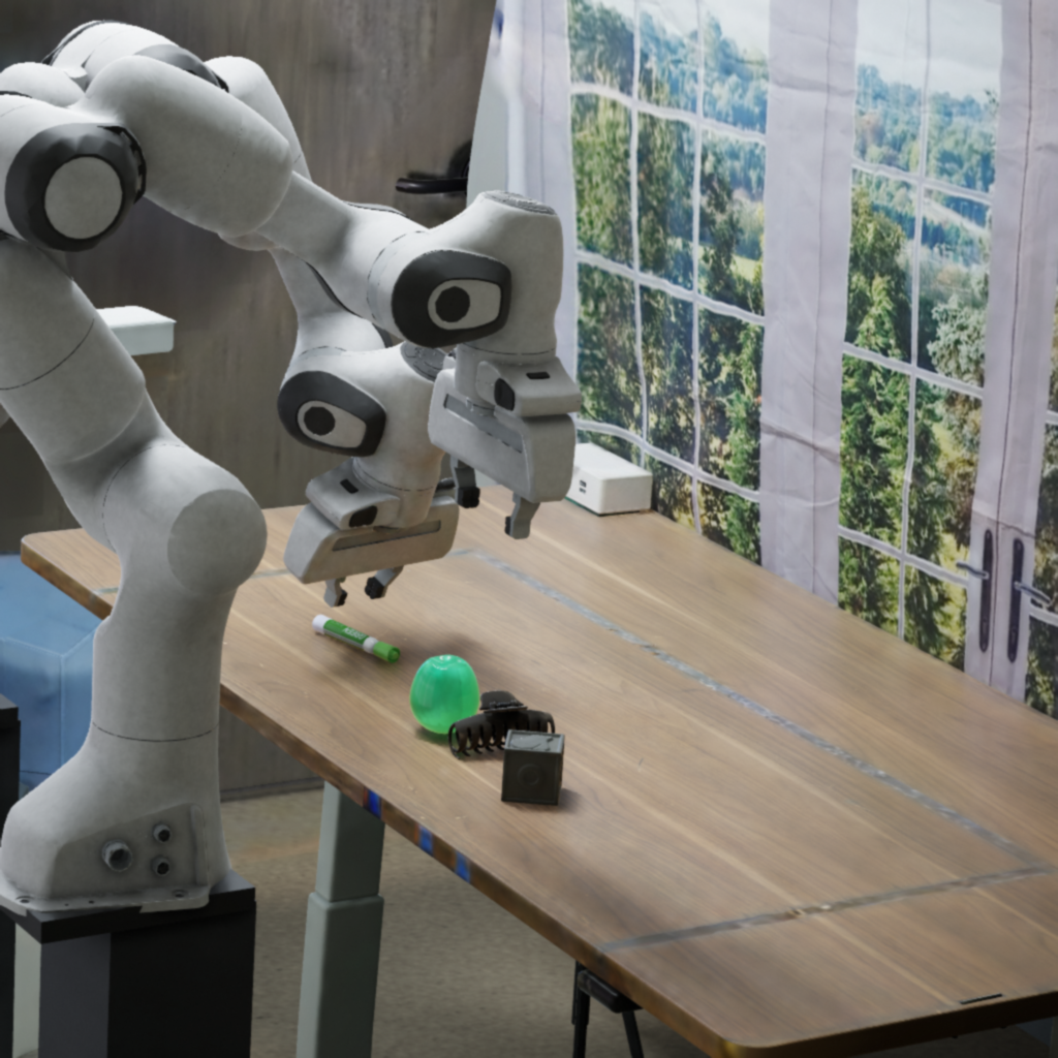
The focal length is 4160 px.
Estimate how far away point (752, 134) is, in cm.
454.6
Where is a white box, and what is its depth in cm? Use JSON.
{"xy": [612, 474], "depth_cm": 480.5}
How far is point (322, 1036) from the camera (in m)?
4.96
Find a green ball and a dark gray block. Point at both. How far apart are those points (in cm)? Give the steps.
Green ball: at (436, 694), depth ≈ 403.0 cm
Dark gray block: at (531, 749), depth ≈ 389.0 cm
Offset across the image ≈ 10.3 cm
Depth offset = 403.0 - 389.0 = 14.0 cm
Distance = sqrt(offset across the image^2 + depth offset^2) = sqrt(10.3^2 + 14.0^2) = 17.4 cm
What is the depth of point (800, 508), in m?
4.57
